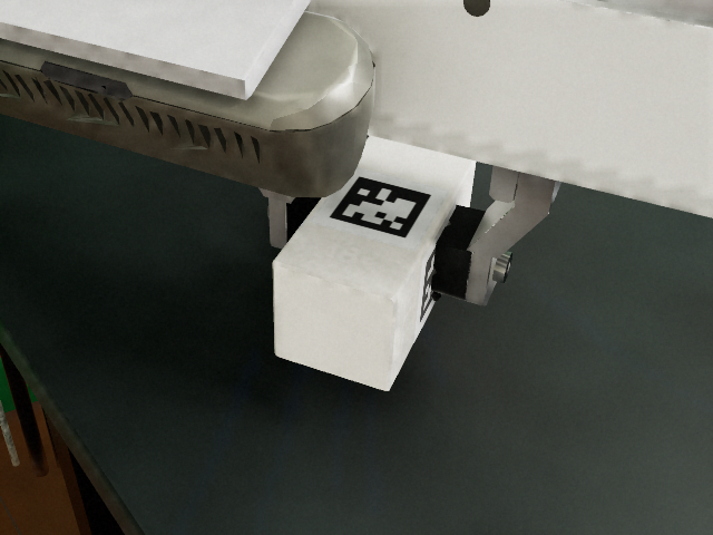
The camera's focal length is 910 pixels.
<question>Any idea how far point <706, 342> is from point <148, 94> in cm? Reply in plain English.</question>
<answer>Around 18.1 centimetres.</answer>
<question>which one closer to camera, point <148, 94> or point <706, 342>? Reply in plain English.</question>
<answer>Point <148, 94> is closest.</answer>
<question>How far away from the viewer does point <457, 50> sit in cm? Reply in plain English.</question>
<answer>17.7 centimetres from the camera.</answer>
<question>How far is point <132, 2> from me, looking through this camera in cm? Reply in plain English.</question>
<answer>Roughly 14.4 centimetres from the viewpoint.</answer>
